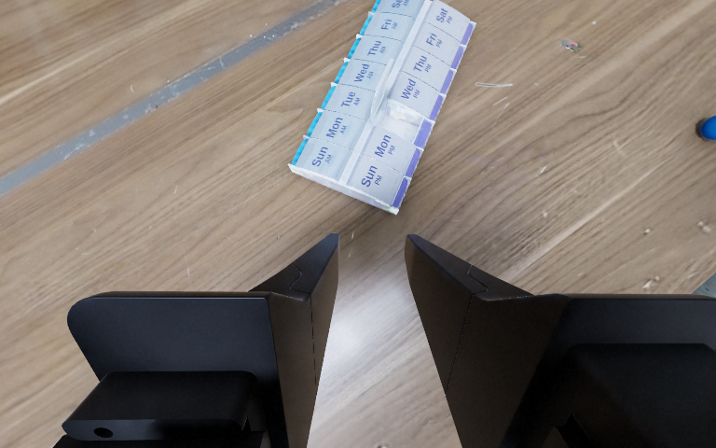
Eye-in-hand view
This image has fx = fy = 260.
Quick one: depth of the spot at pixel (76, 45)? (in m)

Close to 0.297 meters.

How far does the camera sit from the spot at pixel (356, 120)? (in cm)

It's roughly 24.1 centimeters from the lens.

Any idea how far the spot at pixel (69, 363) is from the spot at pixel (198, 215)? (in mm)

The distance is about 162 millimeters.

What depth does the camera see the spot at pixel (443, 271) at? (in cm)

Somewhere near 7.5 centimeters.

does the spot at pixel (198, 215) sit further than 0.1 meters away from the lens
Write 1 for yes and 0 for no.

1

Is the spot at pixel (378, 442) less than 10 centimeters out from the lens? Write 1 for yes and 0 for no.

0

